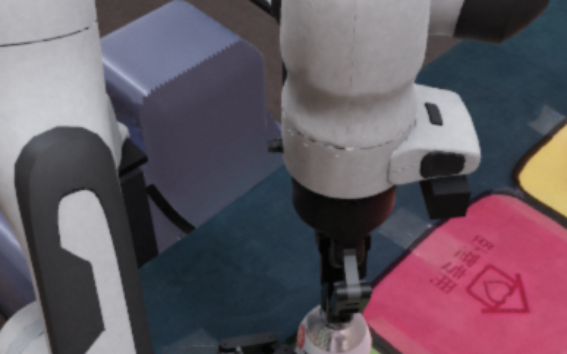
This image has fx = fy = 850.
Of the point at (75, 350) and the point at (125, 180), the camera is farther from the point at (125, 180).
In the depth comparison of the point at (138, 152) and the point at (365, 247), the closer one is the point at (365, 247).
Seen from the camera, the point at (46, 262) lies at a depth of 50 centimeters.
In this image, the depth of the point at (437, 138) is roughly 55 centimeters.
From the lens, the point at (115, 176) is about 52 centimeters away.
